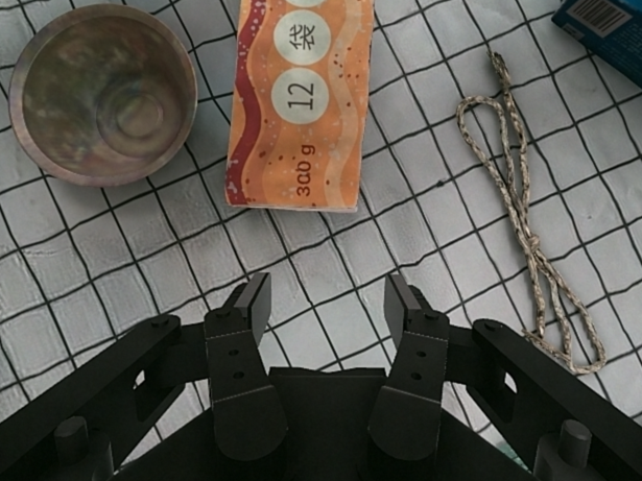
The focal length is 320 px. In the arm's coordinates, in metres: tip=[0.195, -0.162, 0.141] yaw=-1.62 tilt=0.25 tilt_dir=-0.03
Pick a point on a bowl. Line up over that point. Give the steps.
Bowl: at (112, 101)
Where the gripper would land: (328, 266)
Error right in the image ≈ -0.184 m
Error up in the image ≈ 0.135 m
Image right, in the arm's axes = (cos(yaw), sin(yaw)) = (cos(-1.62), sin(-1.62)) = (-0.049, -0.999)
Image up, in the arm's axes = (-sin(yaw), cos(yaw)) = (0.999, -0.049)
Move = error right · image right + error up · image up = -0.184 · (-0.049, -0.999) + 0.135 · (0.999, -0.049) = (0.144, 0.177) m
Goal = tip + move = (0.195, -0.162) + (0.144, 0.177) = (0.339, 0.015) m
Length of the move = √(0.144² + 0.177²) = 0.228 m
Lined up to begin with (within 0.02 m)? 0.228 ≥ 0.02, so no
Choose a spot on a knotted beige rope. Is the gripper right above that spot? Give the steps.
Knotted beige rope: at (530, 247)
Where the gripper would land: (328, 266)
Error right in the image ≈ 0.163 m
Error up in the image ≈ 0.019 m
Image right, in the arm's axes = (cos(yaw), sin(yaw)) = (cos(-1.62), sin(-1.62)) = (-0.049, -0.999)
Image up, in the arm's axes = (-sin(yaw), cos(yaw)) = (0.999, -0.049)
Move = error right · image right + error up · image up = 0.163 · (-0.049, -0.999) + 0.019 · (0.999, -0.049) = (0.011, -0.164) m
Goal = tip + move = (0.195, -0.162) + (0.011, -0.164) = (0.206, -0.326) m
Length of the move = √(0.011² + (-0.164)²) = 0.164 m
Lined up (within 0.02 m)? 0.164 ≥ 0.02, so no
